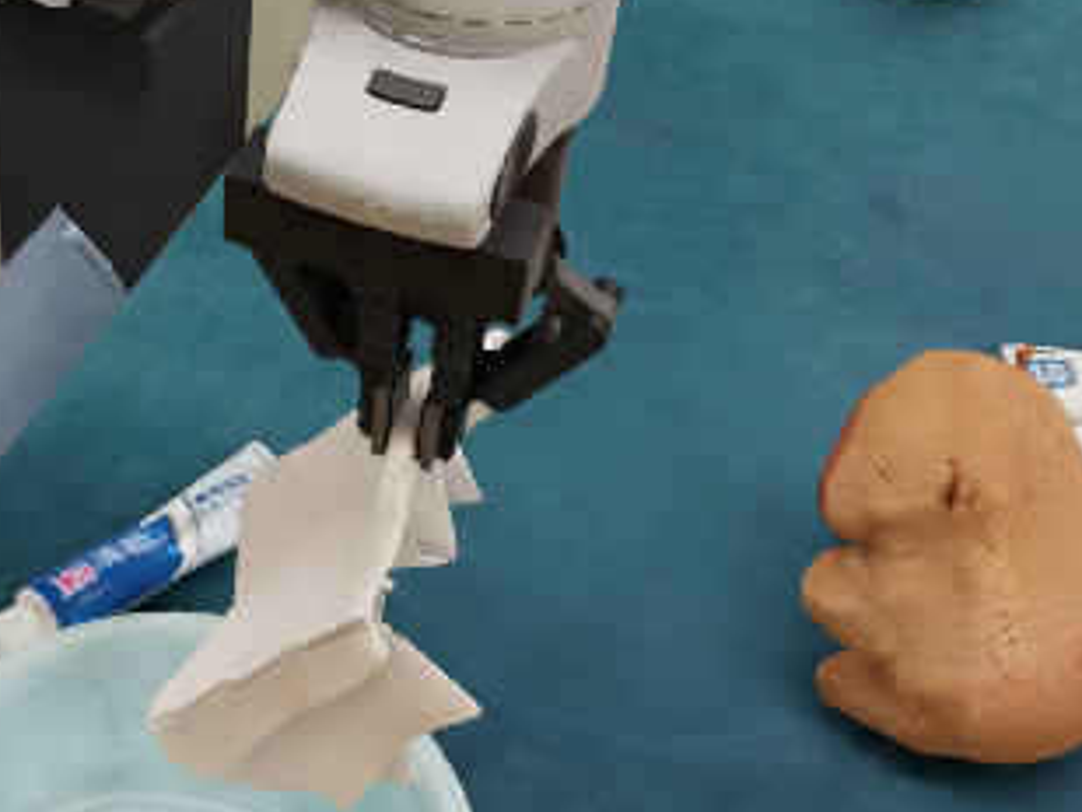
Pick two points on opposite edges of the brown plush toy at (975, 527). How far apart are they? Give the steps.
Actual span ≈ 19.6 cm
Endpoints: (969, 350), (984, 762)
Span in the image = √((984 − 969)² + (762 − 350)²) = 412 px
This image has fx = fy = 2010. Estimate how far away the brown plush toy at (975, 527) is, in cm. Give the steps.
Depth = focal length × actual span ÷ span in the image = 2010 × 19.6 ÷ 412 = 95.6 cm
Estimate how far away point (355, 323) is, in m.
0.700
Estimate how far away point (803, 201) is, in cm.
127.6
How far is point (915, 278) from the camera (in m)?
1.232
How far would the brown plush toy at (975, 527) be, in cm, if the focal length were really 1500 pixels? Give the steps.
Depth = focal length × actual span ÷ span in the image = 1500 × 19.6 ÷ 412 = 71.4 cm
